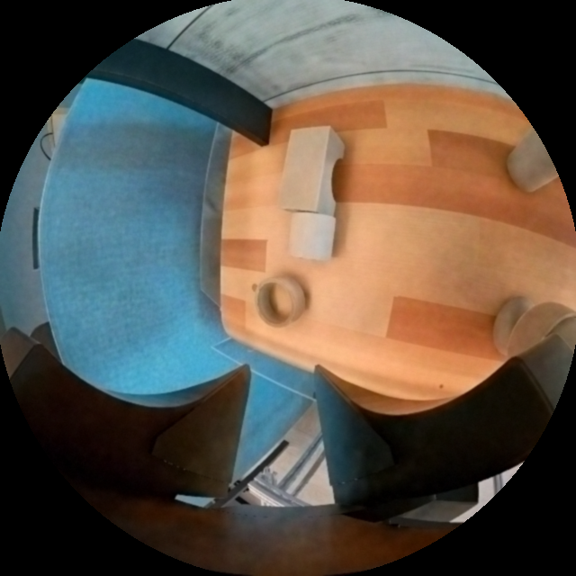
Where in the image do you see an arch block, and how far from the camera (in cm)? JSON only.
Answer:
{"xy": [300, 176], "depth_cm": 11.2}

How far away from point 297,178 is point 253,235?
0.253ft

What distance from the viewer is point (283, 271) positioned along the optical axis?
0.166m

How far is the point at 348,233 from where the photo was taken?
131 millimetres

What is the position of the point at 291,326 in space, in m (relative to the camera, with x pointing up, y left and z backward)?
(-0.032, -0.003, -0.169)

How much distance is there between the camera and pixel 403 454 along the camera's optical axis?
0.90 inches

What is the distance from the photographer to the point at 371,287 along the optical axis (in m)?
0.128

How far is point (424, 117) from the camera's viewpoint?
0.266ft

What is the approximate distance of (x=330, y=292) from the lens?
0.476 feet

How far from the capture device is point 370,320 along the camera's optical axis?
0.430 feet

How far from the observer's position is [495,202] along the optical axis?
0.070m

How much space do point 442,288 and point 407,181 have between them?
0.072 metres

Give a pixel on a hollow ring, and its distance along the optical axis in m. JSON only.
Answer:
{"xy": [298, 311], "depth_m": 0.151}

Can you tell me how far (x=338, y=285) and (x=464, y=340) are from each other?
0.100m

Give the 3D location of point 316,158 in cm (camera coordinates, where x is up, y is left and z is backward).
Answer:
(7.8, -1.7, -10.4)

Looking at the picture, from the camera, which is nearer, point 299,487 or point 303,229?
point 303,229

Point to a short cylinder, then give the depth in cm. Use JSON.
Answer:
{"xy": [319, 238], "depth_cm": 11.7}

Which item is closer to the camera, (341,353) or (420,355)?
(420,355)

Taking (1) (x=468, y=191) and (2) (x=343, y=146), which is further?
(2) (x=343, y=146)

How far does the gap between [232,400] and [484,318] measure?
15.3 cm
